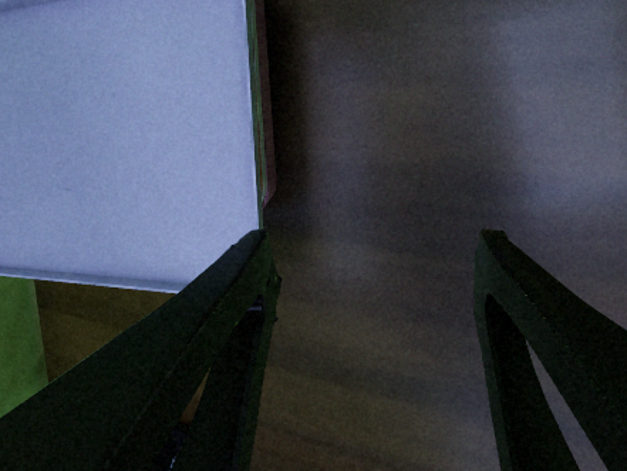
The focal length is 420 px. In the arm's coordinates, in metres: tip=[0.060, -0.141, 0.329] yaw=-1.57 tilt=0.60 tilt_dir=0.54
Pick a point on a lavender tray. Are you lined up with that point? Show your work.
Lavender tray: at (88, 87)
Where the gripper would land if lowered vertically: (478, 166)
Error right in the picture ≈ -0.282 m
Error up in the picture ≈ 0.060 m
Picture right, in the arm's axes = (cos(yaw), sin(yaw)) = (cos(-1.57), sin(-1.57)) = (0.001, -1.000)
Picture up, in the arm's axes = (-sin(yaw), cos(yaw)) = (1.000, 0.001)
Move = error right × picture right + error up × picture up = -0.282 × (0.001, -1.000) + 0.060 × (1.000, 0.001) = (0.060, 0.282) m
Target = tip + move = (0.060, -0.141) + (0.060, 0.282) = (0.120, 0.141) m
Length of the move = √(0.060² + 0.282²) = 0.288 m
Lined up (within 0.02 m)? 0.288 ≥ 0.02, so no
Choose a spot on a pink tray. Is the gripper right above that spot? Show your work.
Pink tray: at (262, 63)
Where the gripper would land if lowered vertically: (478, 166)
Error right in the picture ≈ -0.177 m
Error up in the picture ≈ 0.083 m
Picture right, in the arm's axes = (cos(yaw), sin(yaw)) = (cos(-1.57), sin(-1.57)) = (0.001, -1.000)
Picture up, in the arm's axes = (-sin(yaw), cos(yaw)) = (1.000, 0.001)
Move = error right × picture right + error up × picture up = -0.177 × (0.001, -1.000) + 0.083 × (1.000, 0.001) = (0.083, 0.177) m
Target = tip + move = (0.060, -0.141) + (0.083, 0.177) = (0.143, 0.036) m
Length of the move = √(0.083² + 0.177²) = 0.195 m
Lined up (within 0.02 m)? 0.195 ≥ 0.02, so no
